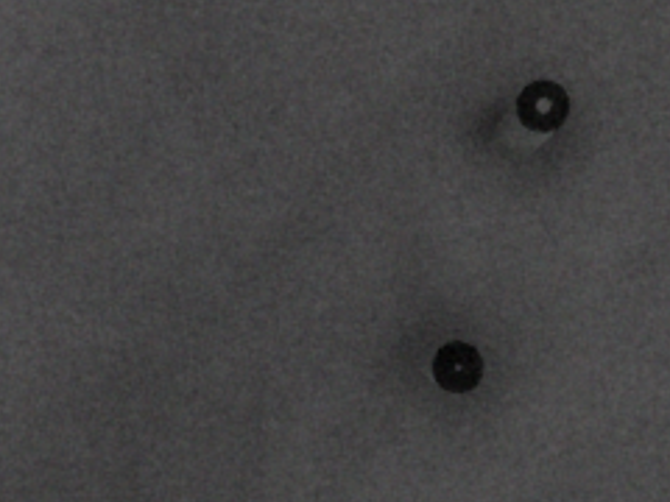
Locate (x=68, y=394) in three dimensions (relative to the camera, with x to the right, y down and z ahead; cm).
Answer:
(-4.9, 2.6, 12.0)

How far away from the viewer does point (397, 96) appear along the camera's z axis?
0.125 m

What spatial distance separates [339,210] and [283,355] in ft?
0.090

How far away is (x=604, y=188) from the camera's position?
122 millimetres

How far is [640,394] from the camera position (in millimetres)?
117

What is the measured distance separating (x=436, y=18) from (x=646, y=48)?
36 millimetres

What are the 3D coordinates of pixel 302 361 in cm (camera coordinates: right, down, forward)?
(-0.6, 2.0, 11.9)

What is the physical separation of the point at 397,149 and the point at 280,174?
0.021 meters

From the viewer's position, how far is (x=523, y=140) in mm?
110

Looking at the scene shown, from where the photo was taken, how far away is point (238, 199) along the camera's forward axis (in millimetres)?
123

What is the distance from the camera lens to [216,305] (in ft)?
0.397

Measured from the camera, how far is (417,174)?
0.403ft

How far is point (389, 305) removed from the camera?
0.394 feet

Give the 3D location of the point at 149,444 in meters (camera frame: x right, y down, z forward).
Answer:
(-0.034, 0.035, 0.118)

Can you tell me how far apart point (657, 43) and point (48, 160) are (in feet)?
0.356

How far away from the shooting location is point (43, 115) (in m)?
0.126

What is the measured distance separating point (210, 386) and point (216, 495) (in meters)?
0.020
